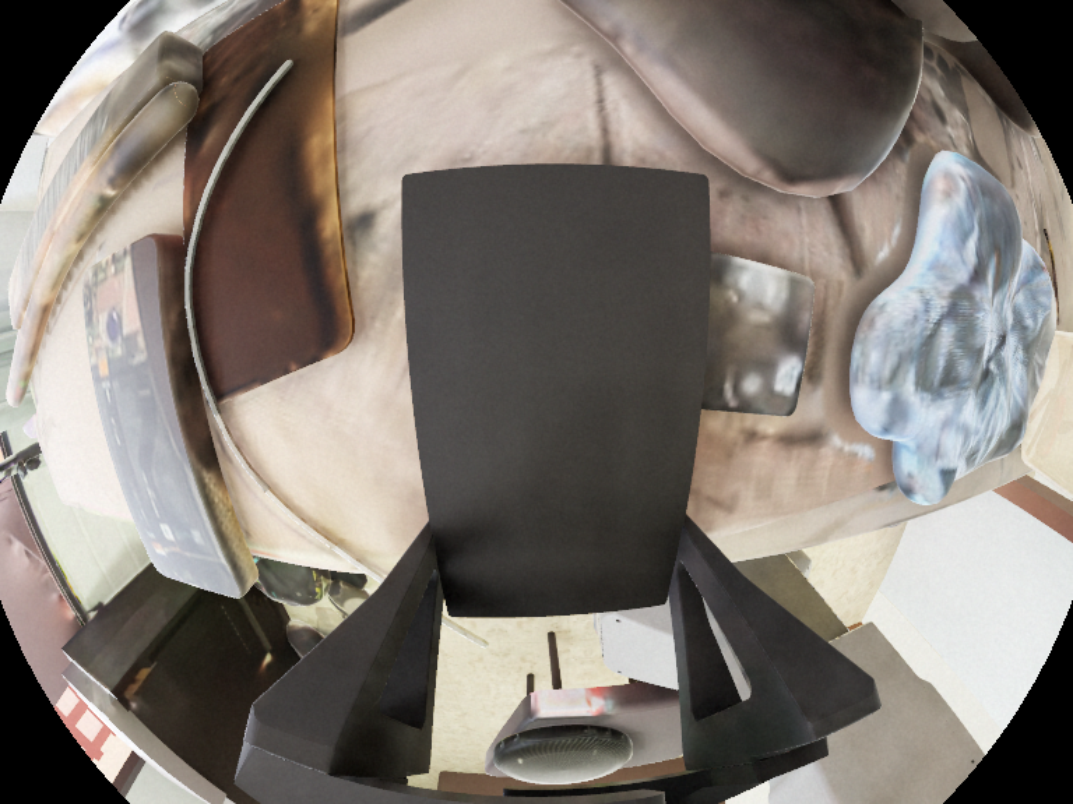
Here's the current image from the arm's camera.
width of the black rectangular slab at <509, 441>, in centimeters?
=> Around 7.1 cm, I'd say.
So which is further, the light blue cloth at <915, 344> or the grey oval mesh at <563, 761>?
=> The grey oval mesh is farther.
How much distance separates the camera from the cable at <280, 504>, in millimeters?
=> 126 mm, roughly.
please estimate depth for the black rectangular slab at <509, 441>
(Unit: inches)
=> I'd say 3.7 in.
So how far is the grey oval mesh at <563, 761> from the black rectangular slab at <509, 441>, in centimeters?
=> Looks like 97.9 cm.
